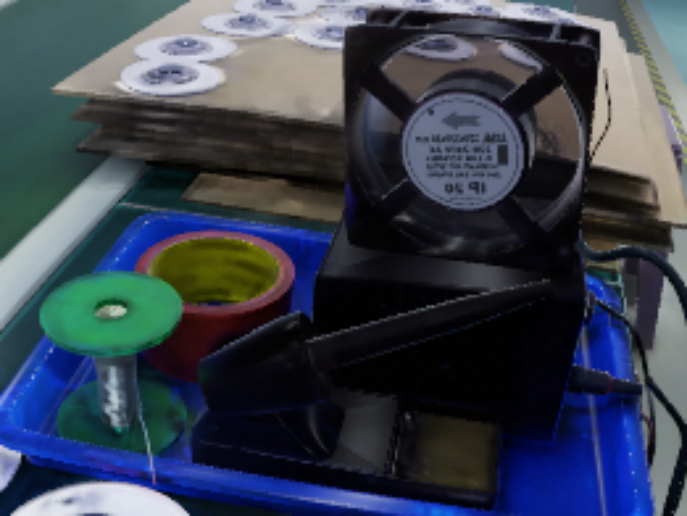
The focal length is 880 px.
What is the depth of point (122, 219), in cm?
61.9
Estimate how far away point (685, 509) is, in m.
1.47
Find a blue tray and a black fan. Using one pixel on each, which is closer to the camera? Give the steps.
Blue tray: pixel (585, 454), depth ≈ 46.7 cm
Black fan: pixel (485, 156), depth ≈ 40.8 cm
Compare the depths: 40.8 < 46.7
Answer: black fan
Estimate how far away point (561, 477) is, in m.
0.45
